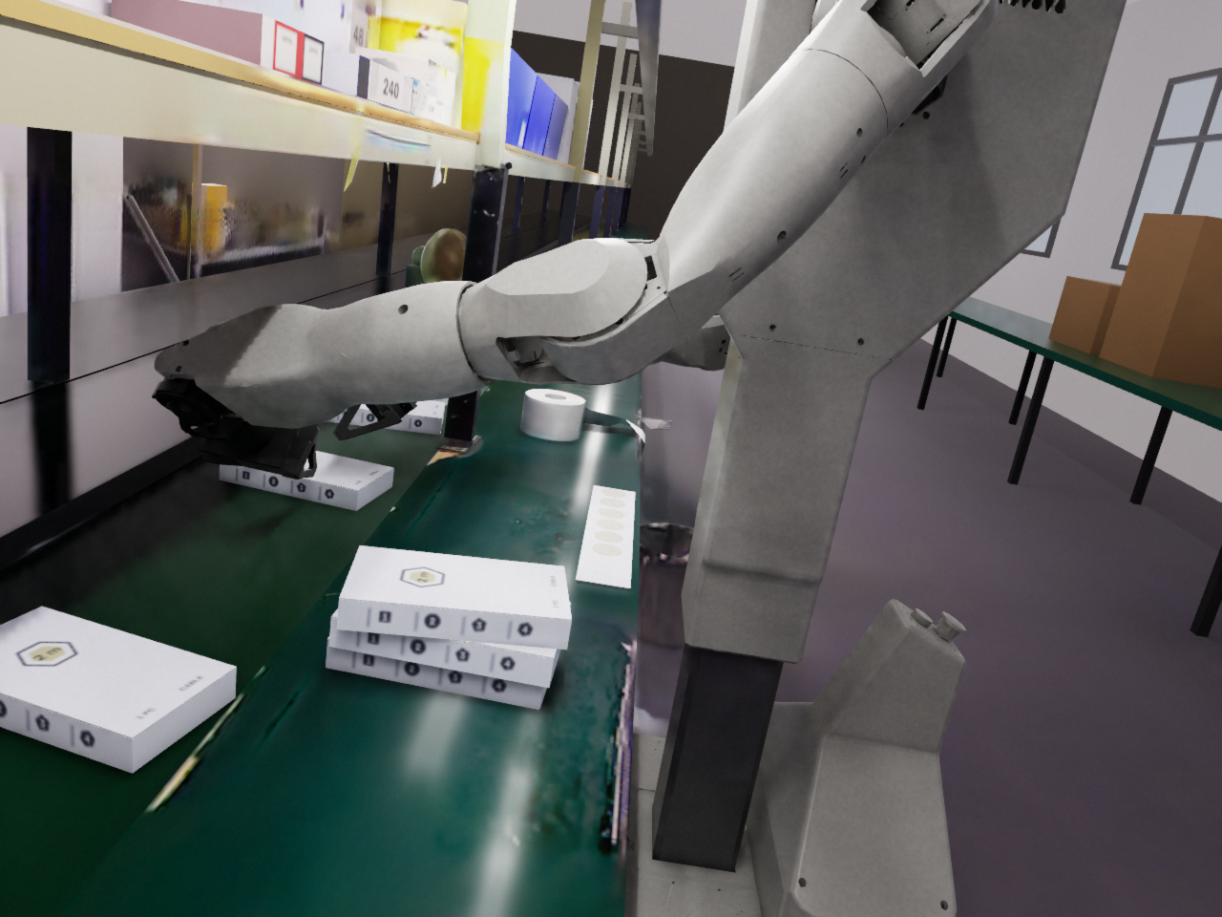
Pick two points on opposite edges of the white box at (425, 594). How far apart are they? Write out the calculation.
True span ≈ 19.0 cm
Edges: (343, 587), (569, 607)
Span in the image = √((569 - 343)² + (607 - 587)²) = 227 px
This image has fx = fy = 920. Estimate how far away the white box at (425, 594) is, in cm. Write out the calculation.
Distance = focal length · true span / span in the image = 920 · 19.0 / 227 = 77.0 cm
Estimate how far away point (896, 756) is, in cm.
127.2
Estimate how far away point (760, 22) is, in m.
0.986
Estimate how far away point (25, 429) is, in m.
1.248
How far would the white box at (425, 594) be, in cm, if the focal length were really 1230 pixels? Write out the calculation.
Distance = focal length · true span / span in the image = 1230 · 19.0 / 227 = 103.0 cm
